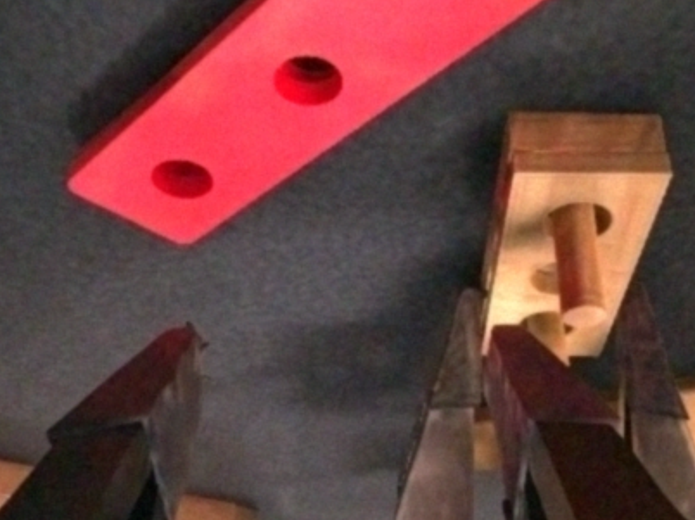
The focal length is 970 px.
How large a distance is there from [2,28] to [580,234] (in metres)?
0.109

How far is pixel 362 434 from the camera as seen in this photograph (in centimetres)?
31.3

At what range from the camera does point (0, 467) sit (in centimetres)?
32.8

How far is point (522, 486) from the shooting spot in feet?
0.453

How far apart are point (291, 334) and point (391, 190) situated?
67 millimetres

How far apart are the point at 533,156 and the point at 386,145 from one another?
31 mm

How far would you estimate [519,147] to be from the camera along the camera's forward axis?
18.0 cm

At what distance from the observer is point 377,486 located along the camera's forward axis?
1.152 ft

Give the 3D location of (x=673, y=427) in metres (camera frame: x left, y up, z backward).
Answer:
(-0.074, -0.038, -0.218)

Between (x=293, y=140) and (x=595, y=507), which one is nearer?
(x=595, y=507)

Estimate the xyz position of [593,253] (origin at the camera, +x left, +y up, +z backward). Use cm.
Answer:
(-4.5, 0.1, -17.8)

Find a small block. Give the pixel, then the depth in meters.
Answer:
[533,126], 0.183 meters

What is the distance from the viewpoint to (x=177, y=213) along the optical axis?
0.640ft

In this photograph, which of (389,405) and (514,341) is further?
(389,405)

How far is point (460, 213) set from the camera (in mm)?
213

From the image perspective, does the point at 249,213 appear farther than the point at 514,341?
Yes

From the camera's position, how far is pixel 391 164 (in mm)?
200

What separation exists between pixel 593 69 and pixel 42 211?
120 millimetres
